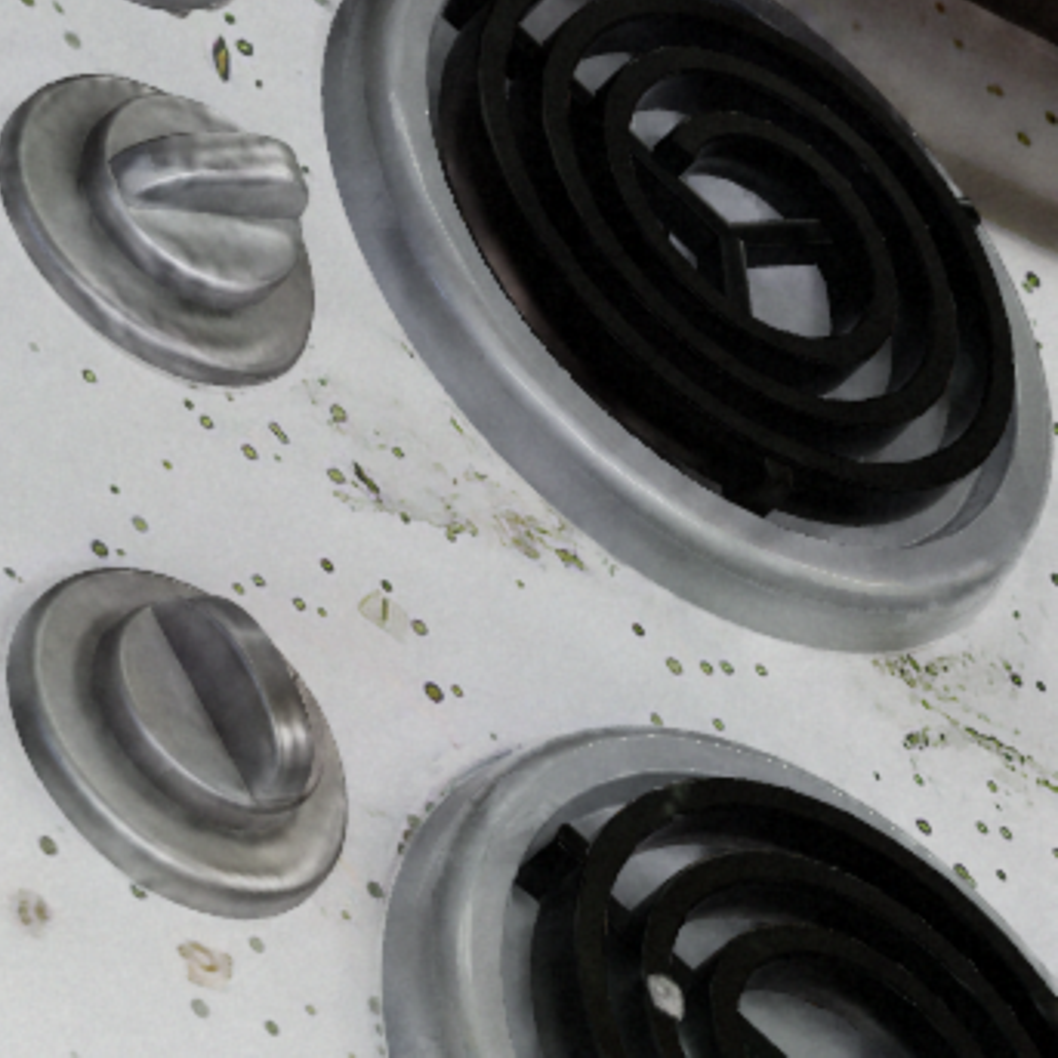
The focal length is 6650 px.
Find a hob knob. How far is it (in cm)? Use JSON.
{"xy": [195, 198], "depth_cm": 94.3}
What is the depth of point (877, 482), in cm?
99.1
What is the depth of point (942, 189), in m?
1.050
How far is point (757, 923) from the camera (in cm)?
93.2
